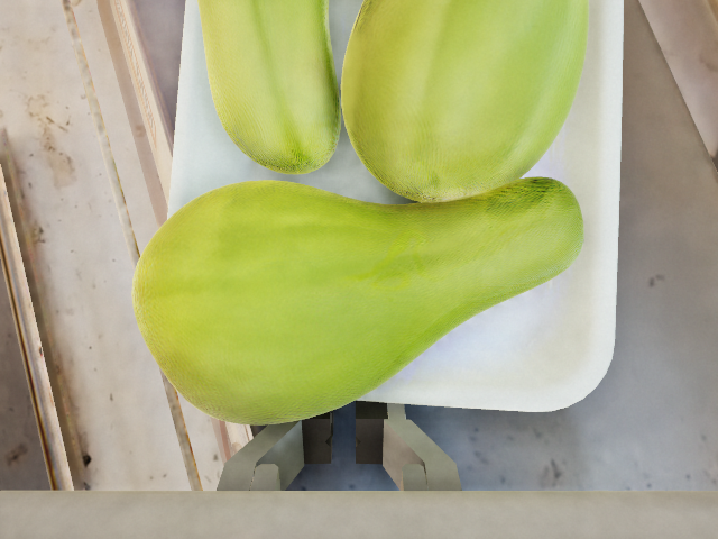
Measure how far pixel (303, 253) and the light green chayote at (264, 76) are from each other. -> 1.9 inches
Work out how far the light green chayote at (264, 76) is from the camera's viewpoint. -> 4.8 inches
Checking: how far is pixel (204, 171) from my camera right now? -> 6.2 inches
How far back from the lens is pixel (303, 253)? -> 4.4 inches
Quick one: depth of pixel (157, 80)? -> 7.1 inches
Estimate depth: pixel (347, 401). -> 4.8 inches
